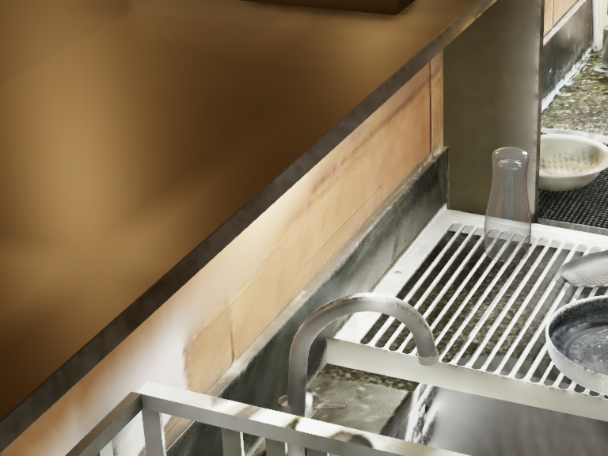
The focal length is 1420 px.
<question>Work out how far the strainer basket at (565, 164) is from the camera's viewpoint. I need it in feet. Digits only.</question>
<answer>6.8</answer>
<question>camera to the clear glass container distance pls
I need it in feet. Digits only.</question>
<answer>5.9</answer>
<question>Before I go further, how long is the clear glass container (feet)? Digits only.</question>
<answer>0.5</answer>
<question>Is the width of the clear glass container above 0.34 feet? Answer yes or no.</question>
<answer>no</answer>
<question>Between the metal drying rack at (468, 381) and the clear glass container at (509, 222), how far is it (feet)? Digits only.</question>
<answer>0.9</answer>
